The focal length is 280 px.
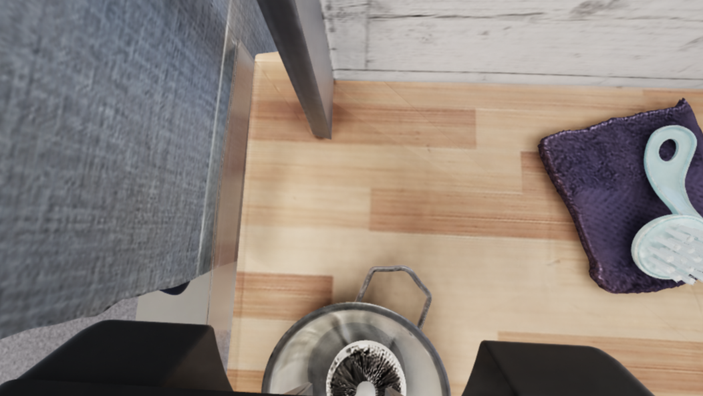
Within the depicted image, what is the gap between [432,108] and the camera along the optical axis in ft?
0.65

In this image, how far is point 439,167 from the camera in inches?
7.64

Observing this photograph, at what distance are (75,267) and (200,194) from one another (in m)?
0.08

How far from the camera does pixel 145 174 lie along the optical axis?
137 mm

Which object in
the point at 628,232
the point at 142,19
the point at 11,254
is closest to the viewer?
the point at 11,254

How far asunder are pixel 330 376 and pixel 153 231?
0.12m

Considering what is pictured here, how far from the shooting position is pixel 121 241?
0.13 meters

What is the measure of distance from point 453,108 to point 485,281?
12.2cm

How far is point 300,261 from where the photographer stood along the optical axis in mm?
193

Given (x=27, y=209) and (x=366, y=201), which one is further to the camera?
(x=366, y=201)

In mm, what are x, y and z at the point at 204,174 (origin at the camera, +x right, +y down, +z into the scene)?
(-98, -16, 188)

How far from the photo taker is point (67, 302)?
106 millimetres

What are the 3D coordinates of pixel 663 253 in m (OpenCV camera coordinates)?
(0.176, 0.030, 0.155)

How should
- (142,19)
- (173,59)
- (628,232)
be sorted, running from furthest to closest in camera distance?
(628,232)
(173,59)
(142,19)

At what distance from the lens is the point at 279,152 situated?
199 mm

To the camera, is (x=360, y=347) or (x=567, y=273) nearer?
(x=360, y=347)

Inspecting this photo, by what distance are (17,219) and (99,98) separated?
0.05 m

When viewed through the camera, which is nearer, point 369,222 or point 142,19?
point 142,19

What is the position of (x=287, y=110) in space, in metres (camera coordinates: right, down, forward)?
(-0.047, -0.065, 0.202)

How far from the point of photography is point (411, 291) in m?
0.19

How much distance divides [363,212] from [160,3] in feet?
0.53

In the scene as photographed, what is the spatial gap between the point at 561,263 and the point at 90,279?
0.26 meters

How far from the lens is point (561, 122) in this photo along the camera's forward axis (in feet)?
0.63
